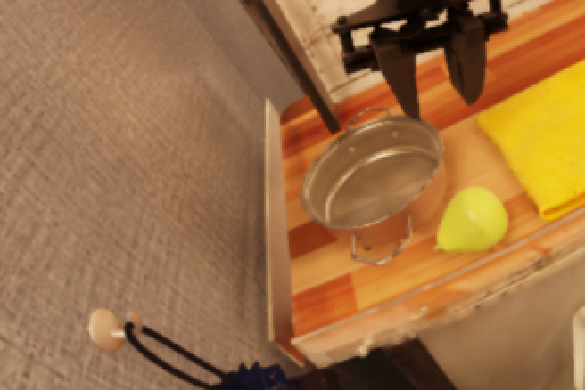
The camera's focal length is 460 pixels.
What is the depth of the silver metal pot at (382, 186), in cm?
29.8
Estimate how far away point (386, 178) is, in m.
0.321
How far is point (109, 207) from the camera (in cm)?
21.1
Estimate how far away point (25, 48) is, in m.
0.201
